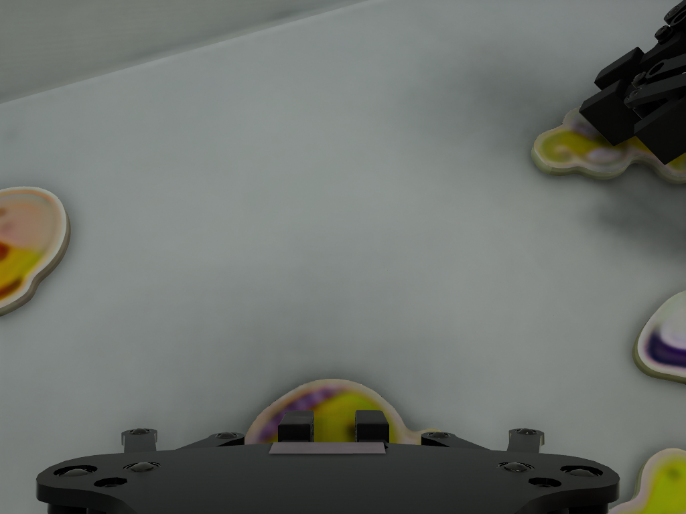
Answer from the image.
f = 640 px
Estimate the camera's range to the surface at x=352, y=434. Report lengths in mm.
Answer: About 174 mm.
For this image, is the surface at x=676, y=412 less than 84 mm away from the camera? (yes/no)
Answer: no
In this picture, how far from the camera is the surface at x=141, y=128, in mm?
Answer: Looks like 242 mm.
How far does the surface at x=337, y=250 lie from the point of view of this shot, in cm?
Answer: Around 21.2 cm.
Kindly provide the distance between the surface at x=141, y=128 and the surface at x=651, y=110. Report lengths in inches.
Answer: Estimated: 7.0 in.
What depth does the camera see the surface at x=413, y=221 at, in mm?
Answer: I'd say 218 mm.
